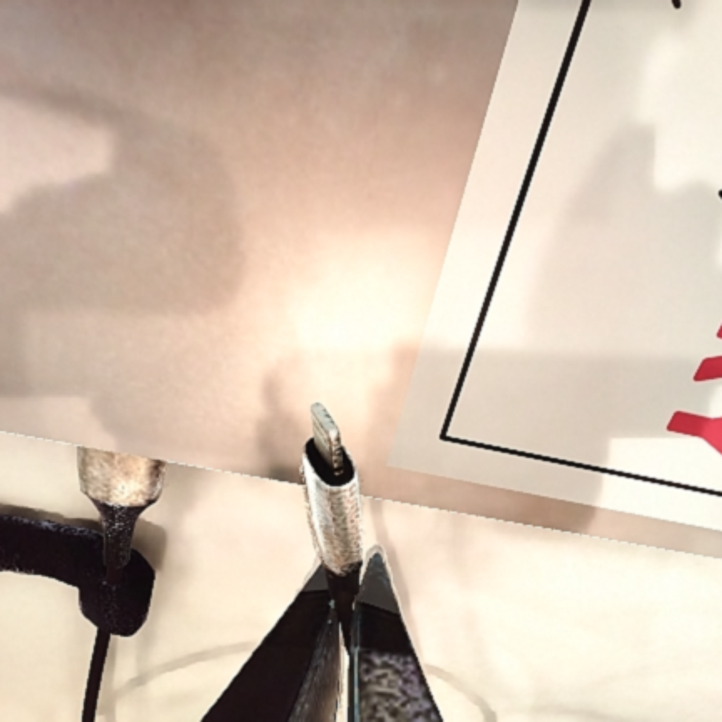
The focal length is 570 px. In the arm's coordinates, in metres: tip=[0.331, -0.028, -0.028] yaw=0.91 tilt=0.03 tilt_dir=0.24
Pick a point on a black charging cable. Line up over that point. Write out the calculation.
Black charging cable: at (89, 717)
Spot straight below the gripper: (360, 494)
Offset right in the picture ≈ -0.067 m
Offset up in the picture ≈ -0.056 m
Picture right, in the arm's axes = (cos(yaw), sin(yaw)) = (cos(0.91), sin(0.91)) = (0.614, 0.790)
Picture up, in the arm's axes = (-sin(yaw), cos(yaw)) = (-0.790, 0.614)
Move = offset right × picture right + offset up × picture up = -0.067 × (0.614, 0.790) + (-0.056) × (-0.790, 0.614) = (0.003, -0.087) m
Goal = tip + move = (0.331, -0.028) + (0.003, -0.087) = (0.334, -0.115) m
Distance to move = √(0.003² + (-0.087)²) = 0.087 m
Already lined up (within 0.02 m)? 0.087 ≥ 0.02, so no
